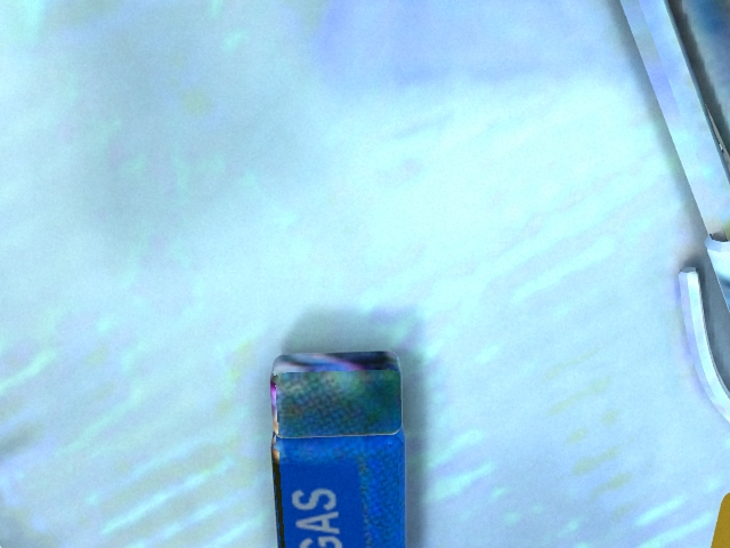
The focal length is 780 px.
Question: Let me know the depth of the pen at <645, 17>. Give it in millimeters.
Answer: ~107 millimeters

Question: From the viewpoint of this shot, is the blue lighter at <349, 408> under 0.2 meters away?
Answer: yes

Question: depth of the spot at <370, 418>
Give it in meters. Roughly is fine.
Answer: ~0.12 meters

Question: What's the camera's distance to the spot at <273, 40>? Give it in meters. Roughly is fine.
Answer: ~0.11 meters

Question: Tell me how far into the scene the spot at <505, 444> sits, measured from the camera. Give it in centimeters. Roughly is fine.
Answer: ~13 centimeters

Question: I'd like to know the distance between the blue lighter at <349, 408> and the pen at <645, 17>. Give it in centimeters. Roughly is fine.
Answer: ~7 centimeters

